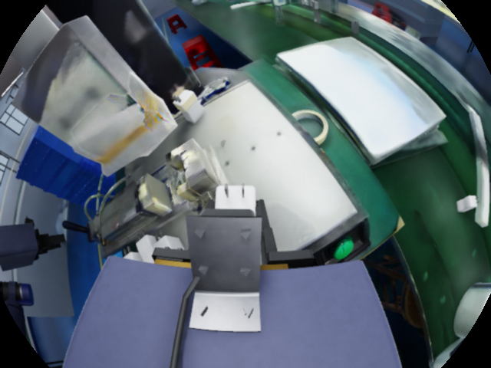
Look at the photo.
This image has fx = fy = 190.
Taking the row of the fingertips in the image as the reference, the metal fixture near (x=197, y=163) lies above it.
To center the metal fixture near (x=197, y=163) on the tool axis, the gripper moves 6.4 cm left and 1.6 cm down.
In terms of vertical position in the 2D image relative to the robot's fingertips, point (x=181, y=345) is further down.
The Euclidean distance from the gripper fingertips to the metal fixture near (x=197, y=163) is 14.0 cm.
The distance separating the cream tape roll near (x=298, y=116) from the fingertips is 34.4 cm.
